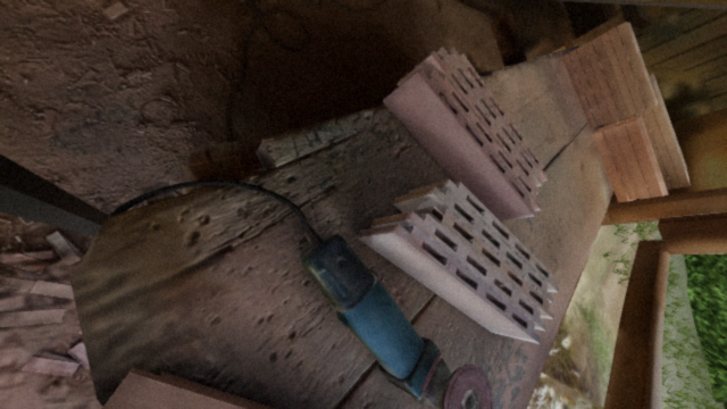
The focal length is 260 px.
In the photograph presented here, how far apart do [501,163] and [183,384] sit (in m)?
0.50

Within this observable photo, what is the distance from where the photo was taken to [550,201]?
72.0 centimetres

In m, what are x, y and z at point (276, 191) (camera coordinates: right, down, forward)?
(-0.101, -0.015, 0.301)

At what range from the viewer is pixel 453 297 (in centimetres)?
39.1

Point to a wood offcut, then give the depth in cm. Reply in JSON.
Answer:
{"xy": [50, 290], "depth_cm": 65.1}

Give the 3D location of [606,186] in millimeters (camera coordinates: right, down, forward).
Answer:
(980, -71, 1043)

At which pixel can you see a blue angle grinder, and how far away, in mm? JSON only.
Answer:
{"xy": [401, 360], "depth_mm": 287}

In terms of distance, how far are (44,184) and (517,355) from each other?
2.750 feet

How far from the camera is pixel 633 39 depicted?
2.962 ft

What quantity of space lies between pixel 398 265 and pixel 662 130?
1456 mm

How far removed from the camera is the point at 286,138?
1.050 ft

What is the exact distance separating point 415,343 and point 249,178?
10.53 inches

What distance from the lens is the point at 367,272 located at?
28.8cm

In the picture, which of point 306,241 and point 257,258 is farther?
point 306,241

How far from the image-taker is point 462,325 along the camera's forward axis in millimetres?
435

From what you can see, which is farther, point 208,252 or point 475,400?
point 475,400

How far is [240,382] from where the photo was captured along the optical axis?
0.25m

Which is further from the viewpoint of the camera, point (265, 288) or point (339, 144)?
point (339, 144)

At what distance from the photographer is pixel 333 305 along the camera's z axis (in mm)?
286
